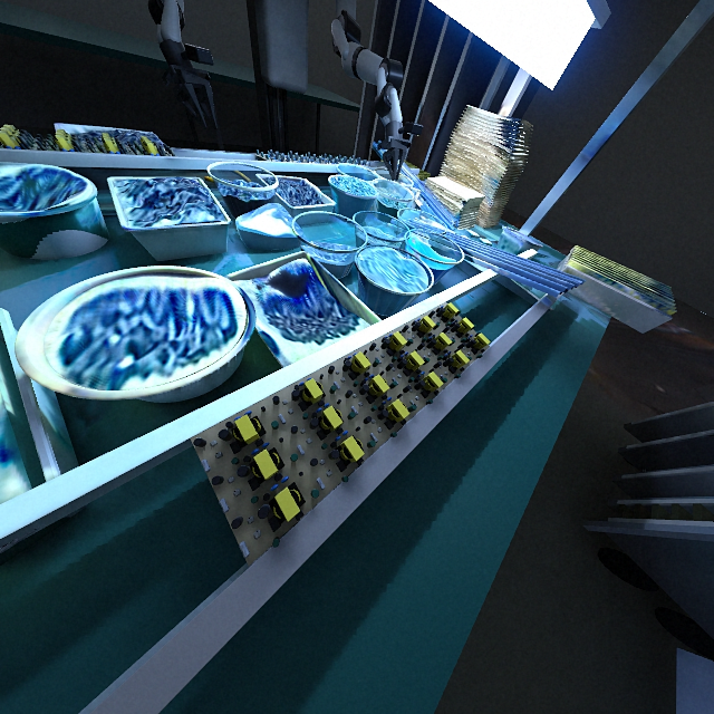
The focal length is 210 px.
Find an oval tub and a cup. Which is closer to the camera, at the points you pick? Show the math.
Oval tub: pixel (175, 317), depth ≈ 26.1 cm
Cup: pixel (394, 270), depth ≈ 40.0 cm
Compare the depths: 26.1 < 40.0
Answer: oval tub
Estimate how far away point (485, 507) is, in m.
0.26
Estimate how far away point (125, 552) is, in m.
0.18
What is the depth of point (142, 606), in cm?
16.8
